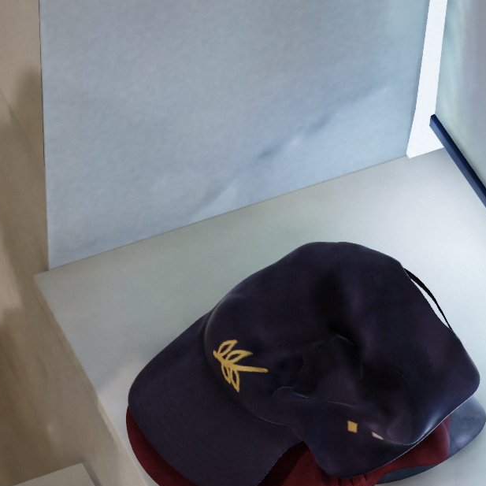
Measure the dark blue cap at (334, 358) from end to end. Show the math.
Physical size ≈ 24.9 cm
Opposite edges: (172, 467), (432, 294)
Size in pixels = √((432 − 172)² + (467 − 294)²) = 312 px
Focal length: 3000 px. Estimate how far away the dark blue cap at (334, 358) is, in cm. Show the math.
Distance = focal length × physical size / size in pixels = 3000 × 24.9 / 312 = 239.4 cm
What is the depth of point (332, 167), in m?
2.649
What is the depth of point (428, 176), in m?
2.661
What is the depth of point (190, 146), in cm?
255.0
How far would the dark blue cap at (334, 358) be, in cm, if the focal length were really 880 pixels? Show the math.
Distance = focal length × physical size / size in pixels = 880 × 24.9 / 312 = 70.2 cm
